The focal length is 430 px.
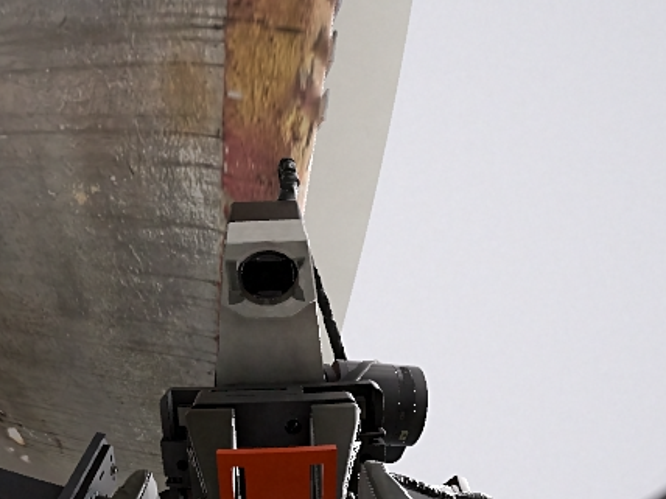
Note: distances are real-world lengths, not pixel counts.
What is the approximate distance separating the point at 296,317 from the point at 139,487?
104 millimetres

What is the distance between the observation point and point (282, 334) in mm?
175

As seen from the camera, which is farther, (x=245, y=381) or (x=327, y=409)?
(x=245, y=381)

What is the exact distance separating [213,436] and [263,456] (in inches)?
2.38

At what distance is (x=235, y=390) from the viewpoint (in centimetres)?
17.8

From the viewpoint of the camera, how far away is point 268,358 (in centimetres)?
18.0

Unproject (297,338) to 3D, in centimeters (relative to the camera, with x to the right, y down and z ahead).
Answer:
(-1.4, 3.7, 17.7)

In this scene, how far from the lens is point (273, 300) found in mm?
156

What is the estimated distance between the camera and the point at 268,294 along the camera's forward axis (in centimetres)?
15.3

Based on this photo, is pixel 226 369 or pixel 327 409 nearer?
pixel 327 409

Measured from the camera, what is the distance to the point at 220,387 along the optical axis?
0.182m

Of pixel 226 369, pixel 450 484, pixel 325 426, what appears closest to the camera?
pixel 325 426

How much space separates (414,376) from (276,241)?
0.169m

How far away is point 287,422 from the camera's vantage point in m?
0.163

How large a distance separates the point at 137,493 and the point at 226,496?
0.079 feet

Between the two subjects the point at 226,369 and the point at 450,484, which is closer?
the point at 226,369

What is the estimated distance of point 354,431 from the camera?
0.147 m

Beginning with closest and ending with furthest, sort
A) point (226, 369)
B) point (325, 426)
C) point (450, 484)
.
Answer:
point (325, 426), point (226, 369), point (450, 484)

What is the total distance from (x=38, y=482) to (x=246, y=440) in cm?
36.4

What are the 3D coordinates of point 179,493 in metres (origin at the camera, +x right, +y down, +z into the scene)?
(-0.070, 0.116, 0.170)

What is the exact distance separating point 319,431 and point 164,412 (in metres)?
0.073

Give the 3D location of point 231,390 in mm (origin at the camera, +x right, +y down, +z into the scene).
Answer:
(-44, 62, 178)

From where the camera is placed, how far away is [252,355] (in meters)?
0.178
